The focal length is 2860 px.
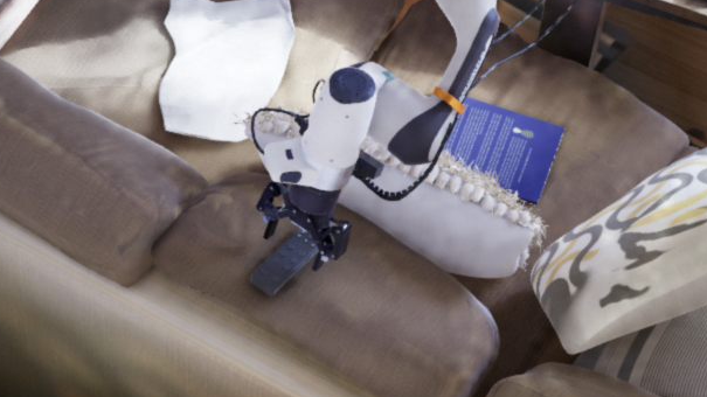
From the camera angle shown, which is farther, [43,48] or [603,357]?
[43,48]

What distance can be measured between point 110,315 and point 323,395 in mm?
374

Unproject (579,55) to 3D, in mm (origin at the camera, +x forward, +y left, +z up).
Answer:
(5022, -396, 252)

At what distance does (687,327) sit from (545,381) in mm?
366

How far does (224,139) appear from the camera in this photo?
4.851 meters

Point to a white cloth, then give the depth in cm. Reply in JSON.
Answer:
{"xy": [221, 78], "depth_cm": 492.2}

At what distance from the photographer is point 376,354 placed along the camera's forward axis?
4278mm

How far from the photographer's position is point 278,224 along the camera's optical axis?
4.430 meters

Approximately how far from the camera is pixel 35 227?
439.8 centimetres

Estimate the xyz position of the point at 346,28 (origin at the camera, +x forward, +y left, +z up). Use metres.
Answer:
(5.002, 0.012, 0.298)

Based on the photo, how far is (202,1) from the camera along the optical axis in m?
5.006

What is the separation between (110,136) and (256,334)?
406 mm

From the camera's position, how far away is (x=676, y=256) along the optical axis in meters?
4.345

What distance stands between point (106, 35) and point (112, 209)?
68.9 centimetres

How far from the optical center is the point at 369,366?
14.003 feet

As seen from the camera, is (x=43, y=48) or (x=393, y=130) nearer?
(x=393, y=130)

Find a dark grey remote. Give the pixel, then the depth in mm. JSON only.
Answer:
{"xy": [297, 258], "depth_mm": 4353}

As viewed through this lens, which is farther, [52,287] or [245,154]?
[245,154]

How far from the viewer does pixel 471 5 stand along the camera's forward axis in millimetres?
4201
